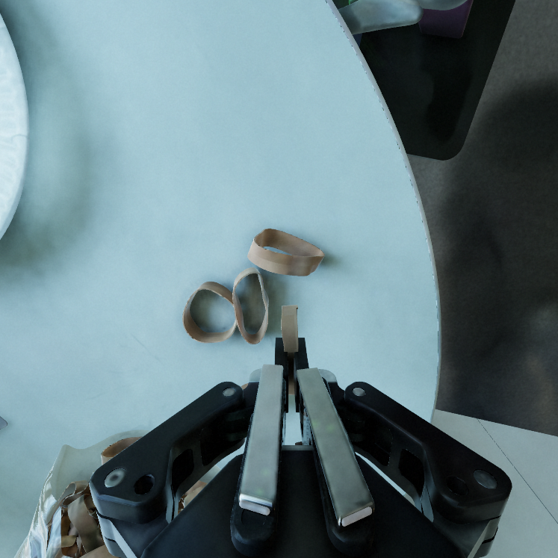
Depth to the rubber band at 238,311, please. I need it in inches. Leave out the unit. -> 8.3
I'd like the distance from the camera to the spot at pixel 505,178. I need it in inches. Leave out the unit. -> 47.5
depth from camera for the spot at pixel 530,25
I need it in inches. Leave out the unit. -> 40.7
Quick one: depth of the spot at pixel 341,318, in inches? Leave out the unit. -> 8.8
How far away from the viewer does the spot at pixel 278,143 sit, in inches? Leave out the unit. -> 7.2
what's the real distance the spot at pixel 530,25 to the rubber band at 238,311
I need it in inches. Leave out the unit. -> 60.4
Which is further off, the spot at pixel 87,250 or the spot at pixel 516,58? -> spot at pixel 516,58
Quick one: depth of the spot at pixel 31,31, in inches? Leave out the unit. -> 6.5
